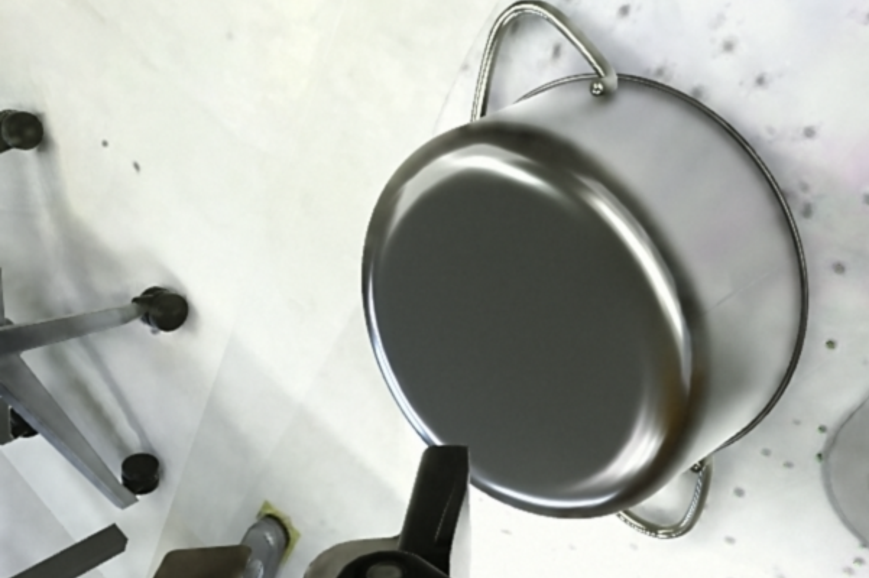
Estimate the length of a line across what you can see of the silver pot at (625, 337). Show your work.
Actual span ≈ 12.6 cm
Edges: (397, 167), (766, 414)
Span in pixels = sqrt((766 - 397)^2 + (414 - 167)^2) = 444 px
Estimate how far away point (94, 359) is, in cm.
169.5
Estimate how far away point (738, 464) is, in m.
0.304
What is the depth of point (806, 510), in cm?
29.5
